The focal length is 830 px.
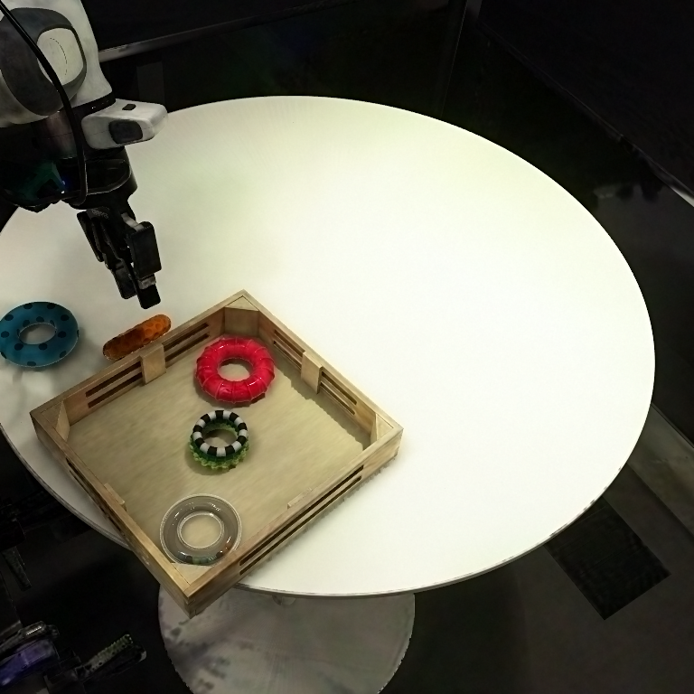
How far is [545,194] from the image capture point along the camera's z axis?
4.344 feet

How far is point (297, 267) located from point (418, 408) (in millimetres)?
284

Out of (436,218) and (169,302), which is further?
(436,218)

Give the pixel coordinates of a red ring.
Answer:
[209,379]

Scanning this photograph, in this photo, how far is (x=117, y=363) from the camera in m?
0.952

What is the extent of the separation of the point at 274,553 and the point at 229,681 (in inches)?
42.30

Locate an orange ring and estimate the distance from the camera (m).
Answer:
[164,325], 0.982 m

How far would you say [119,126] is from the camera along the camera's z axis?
2.674 ft

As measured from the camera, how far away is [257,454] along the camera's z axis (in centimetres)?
94.9

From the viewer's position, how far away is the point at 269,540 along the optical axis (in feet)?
2.780

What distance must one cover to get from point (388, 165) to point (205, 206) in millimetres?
308

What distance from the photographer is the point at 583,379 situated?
1076 mm

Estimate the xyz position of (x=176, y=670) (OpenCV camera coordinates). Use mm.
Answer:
(-372, 707, 1806)

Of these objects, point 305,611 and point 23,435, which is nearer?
point 23,435

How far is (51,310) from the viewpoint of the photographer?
102.9 centimetres

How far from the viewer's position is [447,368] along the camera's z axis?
106.6cm

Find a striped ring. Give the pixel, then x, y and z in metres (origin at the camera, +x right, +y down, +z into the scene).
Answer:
(201, 421), at (-0.164, 0.084, 0.930)

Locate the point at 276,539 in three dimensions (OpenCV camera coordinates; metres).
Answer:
(-0.072, 0.199, 0.855)

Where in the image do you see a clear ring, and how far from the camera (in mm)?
(224, 508), 877 mm

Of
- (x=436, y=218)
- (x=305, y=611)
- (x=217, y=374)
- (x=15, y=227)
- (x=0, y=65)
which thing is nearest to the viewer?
(x=0, y=65)

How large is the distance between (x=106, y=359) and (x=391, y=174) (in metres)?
0.555

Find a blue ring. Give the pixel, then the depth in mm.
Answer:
(45, 357), 988 mm
